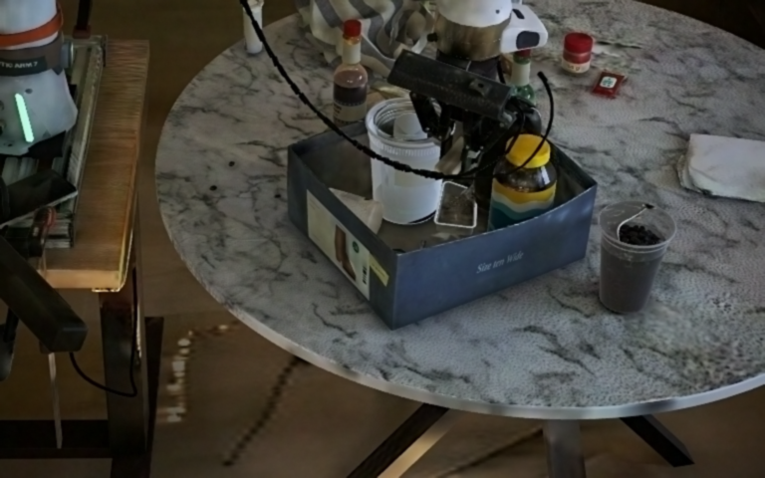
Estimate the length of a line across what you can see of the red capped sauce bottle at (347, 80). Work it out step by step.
Physical span: about 4.7 cm
Endpoints: (333, 80), (367, 80)
Apparent span = 367 - 333 = 34 px
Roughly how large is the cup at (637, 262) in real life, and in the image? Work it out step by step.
Physical span: about 13.7 cm
Endpoints: (636, 201), (639, 310)
Apparent span = sqrt((639 - 636)^2 + (310 - 201)^2) = 109 px
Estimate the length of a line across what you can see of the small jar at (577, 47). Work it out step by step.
Physical span: about 6.6 cm
Endpoints: (574, 75), (579, 32)
Apparent span = sqrt((579 - 574)^2 + (75 - 32)^2) = 43 px
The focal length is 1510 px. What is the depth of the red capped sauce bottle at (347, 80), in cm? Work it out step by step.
Distance from the camera = focal length * physical span / apparent span = 1510 * 4.7 / 34 = 208.7 cm
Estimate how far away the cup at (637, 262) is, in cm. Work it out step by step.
Distance from the camera = focal length * physical span / apparent span = 1510 * 13.7 / 109 = 189.8 cm
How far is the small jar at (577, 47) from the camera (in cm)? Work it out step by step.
Distance from the camera = focal length * physical span / apparent span = 1510 * 6.6 / 43 = 231.8 cm
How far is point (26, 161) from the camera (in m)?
2.09
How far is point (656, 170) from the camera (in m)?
2.14
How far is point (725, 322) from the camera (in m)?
1.88
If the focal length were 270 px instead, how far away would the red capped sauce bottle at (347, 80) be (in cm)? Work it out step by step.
Distance from the camera = focal length * physical span / apparent span = 270 * 4.7 / 34 = 37.3 cm
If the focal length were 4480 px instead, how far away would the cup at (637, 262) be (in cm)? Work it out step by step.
Distance from the camera = focal length * physical span / apparent span = 4480 * 13.7 / 109 = 563.1 cm
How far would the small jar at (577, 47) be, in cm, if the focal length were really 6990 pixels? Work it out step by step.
Distance from the camera = focal length * physical span / apparent span = 6990 * 6.6 / 43 = 1072.9 cm
